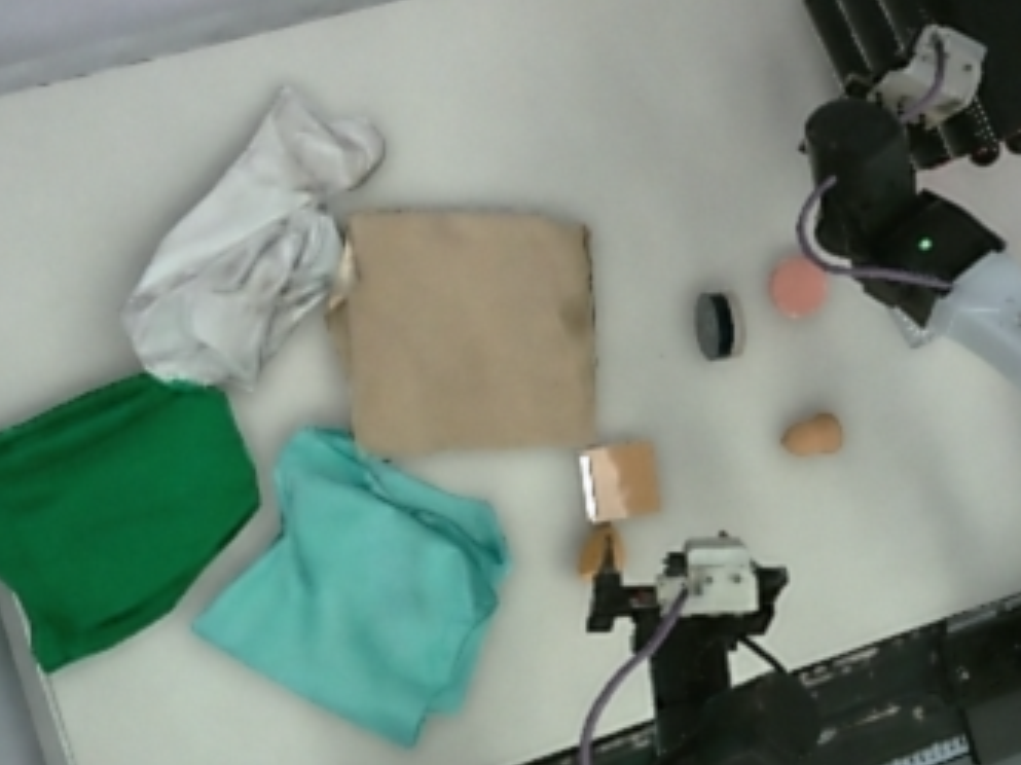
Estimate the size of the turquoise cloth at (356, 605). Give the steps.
Actual size ≈ 21.8 cm
Edge pixels: (310, 700), (420, 478)
Size in pixels = √((420 − 310)² + (700 − 478)²) = 248 px
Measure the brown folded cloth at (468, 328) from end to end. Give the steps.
Actual size ≈ 24.0 cm
Edge pixels: (330, 335), (594, 323)
Size in pixels = √((594 − 330)² + (335 − 323)²) = 264 px
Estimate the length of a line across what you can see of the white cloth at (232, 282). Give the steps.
Actual size ≈ 29.3 cm
Edge pixels: (159, 379), (357, 117)
Size in pixels = √((357 − 159)² + (379 − 117)²) = 328 px
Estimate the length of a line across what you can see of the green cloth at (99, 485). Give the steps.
Actual size ≈ 20.6 cm
Edge pixels: (59, 404), (165, 616)
Size in pixels = √((165 − 59)² + (616 − 404)²) = 237 px
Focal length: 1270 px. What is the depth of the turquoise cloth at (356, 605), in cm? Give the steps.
Depth = focal length × actual size / size in pixels = 1270 × 21.8 / 248 = 111.6 cm
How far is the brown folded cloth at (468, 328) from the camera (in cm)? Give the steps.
Depth = focal length × actual size / size in pixels = 1270 × 24.0 / 264 = 115.5 cm
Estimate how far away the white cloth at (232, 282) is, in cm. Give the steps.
Depth = focal length × actual size / size in pixels = 1270 × 29.3 / 328 = 113.4 cm
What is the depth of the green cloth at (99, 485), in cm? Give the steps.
Depth = focal length × actual size / size in pixels = 1270 × 20.6 / 237 = 110.4 cm
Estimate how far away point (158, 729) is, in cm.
111.5
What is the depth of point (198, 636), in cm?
111.9
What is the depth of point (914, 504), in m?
1.24
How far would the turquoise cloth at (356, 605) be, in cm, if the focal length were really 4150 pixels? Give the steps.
Depth = focal length × actual size / size in pixels = 4150 × 21.8 / 248 = 364.8 cm
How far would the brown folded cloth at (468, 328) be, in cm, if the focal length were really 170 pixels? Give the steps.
Depth = focal length × actual size / size in pixels = 170 × 24.0 / 264 = 15.5 cm
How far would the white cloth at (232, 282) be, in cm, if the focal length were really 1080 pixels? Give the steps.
Depth = focal length × actual size / size in pixels = 1080 × 29.3 / 328 = 96.5 cm
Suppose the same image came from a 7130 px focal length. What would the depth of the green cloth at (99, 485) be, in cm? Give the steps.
Depth = focal length × actual size / size in pixels = 7130 × 20.6 / 237 = 619.7 cm
